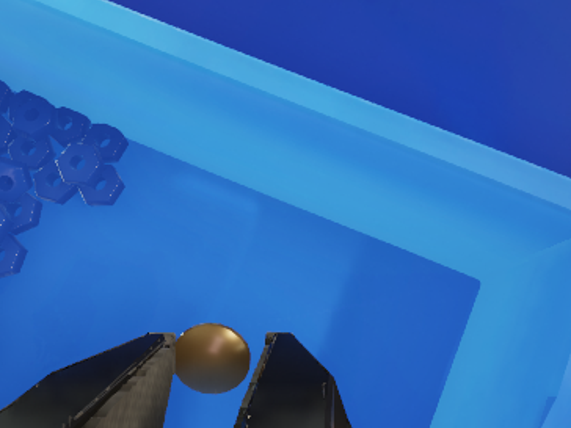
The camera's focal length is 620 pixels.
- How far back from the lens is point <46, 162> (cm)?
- 12.2 cm
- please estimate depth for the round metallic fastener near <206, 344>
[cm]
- 8.0 cm
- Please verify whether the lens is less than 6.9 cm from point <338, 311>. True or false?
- false
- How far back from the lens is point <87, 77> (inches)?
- 3.9 in
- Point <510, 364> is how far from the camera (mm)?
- 84 mm
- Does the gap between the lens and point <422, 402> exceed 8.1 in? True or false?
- false
